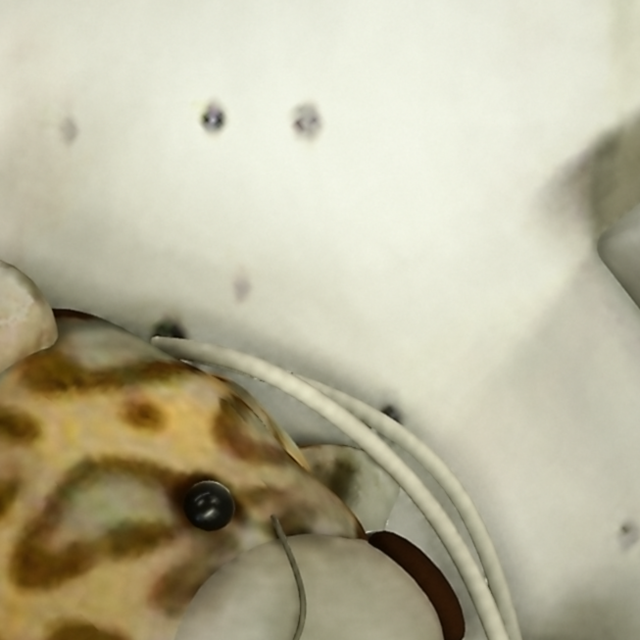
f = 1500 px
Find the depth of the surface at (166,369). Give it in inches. Its depth is about 4.0 in.
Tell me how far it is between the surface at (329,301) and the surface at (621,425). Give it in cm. ~2.6 cm
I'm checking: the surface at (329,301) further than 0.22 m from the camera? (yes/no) No
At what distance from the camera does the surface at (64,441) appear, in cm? I'd estimate 9.5 cm.
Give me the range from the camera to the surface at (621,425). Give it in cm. Around 12.5 cm.
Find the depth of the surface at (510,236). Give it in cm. The surface at (510,236) sits about 12.6 cm away.
